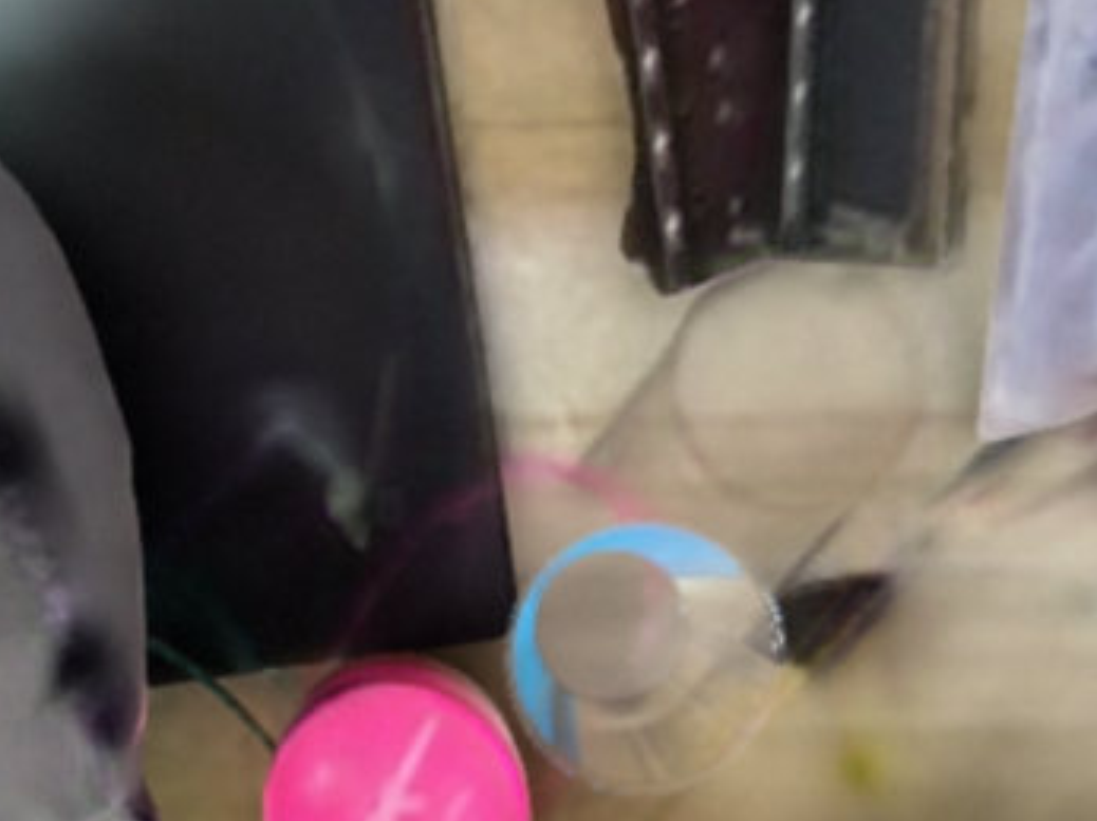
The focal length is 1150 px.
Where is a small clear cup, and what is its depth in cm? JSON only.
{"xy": [654, 657], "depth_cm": 22.5}
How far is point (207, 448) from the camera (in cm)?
22.1
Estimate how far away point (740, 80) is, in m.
0.216
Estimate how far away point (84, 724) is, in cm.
16.6
